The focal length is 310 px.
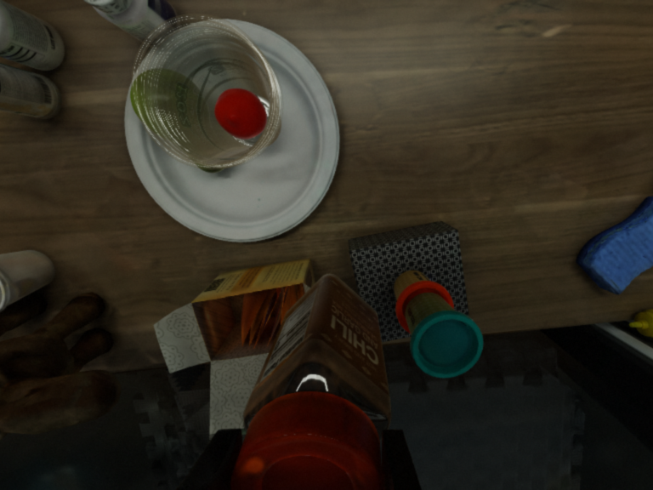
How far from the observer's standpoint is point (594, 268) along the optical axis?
33.9cm

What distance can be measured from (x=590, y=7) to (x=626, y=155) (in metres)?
0.165

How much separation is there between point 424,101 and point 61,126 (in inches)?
15.43

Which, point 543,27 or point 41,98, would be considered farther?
point 41,98

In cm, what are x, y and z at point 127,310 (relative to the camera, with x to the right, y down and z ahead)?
(-24.3, 8.1, 40.7)

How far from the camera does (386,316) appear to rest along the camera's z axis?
12.91 inches

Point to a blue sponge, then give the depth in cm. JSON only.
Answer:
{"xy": [643, 238], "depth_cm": 32.7}

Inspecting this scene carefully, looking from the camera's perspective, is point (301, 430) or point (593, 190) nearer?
point (301, 430)

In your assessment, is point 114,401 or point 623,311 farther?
point 623,311

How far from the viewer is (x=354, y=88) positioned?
331 millimetres

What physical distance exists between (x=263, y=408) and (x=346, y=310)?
0.064m

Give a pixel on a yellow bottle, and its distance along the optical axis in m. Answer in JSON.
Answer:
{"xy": [649, 327], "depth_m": 0.353}

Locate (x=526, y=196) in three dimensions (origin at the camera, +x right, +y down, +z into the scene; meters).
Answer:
(0.241, -0.058, 0.349)

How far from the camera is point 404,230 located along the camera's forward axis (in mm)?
343

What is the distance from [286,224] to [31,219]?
293mm

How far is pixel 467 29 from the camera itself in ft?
1.021

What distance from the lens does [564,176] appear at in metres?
0.341

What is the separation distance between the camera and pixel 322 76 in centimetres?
33.0

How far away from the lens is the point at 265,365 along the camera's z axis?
0.453ft

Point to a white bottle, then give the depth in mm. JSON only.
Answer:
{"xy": [29, 44], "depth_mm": 304}
